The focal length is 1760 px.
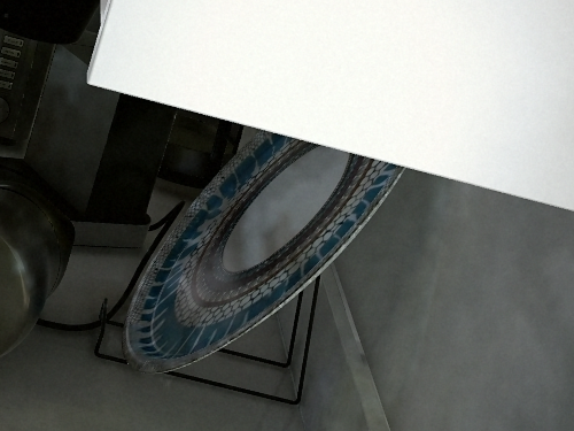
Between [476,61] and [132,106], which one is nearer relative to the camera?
[476,61]

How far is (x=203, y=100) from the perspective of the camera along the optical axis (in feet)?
2.376

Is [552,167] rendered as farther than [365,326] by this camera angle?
No

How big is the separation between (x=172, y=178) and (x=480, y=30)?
1525 millimetres

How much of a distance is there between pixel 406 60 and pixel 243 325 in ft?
2.741

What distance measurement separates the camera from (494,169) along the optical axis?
74.8 centimetres

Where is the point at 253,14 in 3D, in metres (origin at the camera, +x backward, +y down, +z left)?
(-0.714, -0.082, 0.014)

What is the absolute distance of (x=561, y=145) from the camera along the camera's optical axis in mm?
747

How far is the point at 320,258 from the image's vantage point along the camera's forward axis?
1.555 metres

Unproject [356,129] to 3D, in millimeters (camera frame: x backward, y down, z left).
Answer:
(-735, -36, -29)

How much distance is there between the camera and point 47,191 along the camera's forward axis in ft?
6.544

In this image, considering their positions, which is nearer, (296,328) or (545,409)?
(545,409)

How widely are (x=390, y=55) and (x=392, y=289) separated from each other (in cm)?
90.2

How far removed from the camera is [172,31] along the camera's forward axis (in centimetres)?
71.3

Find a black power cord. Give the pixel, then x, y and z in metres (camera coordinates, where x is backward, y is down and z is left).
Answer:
[168,223], at (-1.921, 0.009, 0.130)

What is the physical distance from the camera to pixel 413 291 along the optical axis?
154.6 cm

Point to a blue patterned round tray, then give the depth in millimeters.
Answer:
(289, 241), 1635 millimeters

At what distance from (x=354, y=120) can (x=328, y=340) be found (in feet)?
3.197

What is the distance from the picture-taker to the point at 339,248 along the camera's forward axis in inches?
59.37
